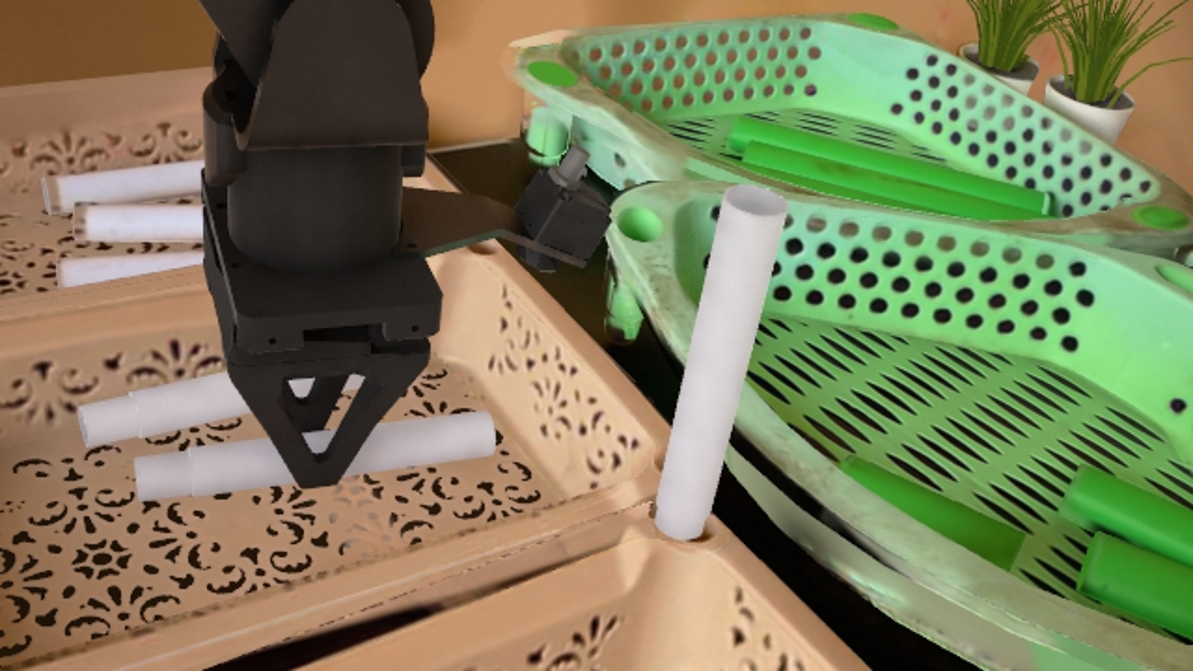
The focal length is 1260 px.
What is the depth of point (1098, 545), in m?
0.492
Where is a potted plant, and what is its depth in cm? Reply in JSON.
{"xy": [1091, 75], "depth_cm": 79.0}
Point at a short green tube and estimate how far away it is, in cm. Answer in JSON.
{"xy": [1139, 571], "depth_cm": 48.3}
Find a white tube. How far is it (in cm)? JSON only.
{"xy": [256, 465], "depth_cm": 47.4}
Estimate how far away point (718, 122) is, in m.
0.826
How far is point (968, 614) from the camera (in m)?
0.447
